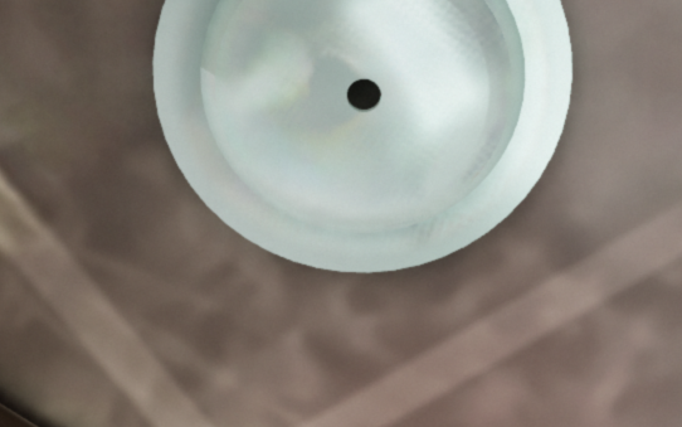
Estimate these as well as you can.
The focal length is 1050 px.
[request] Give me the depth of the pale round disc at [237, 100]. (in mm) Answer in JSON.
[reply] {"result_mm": 122}
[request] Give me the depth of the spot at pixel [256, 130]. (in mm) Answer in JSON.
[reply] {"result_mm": 123}
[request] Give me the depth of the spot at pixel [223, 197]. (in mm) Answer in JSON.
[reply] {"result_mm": 132}
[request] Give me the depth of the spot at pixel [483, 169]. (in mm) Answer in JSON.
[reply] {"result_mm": 127}
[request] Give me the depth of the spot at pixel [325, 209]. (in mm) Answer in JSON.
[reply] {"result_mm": 128}
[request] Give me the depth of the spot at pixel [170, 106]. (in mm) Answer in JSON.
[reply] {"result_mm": 128}
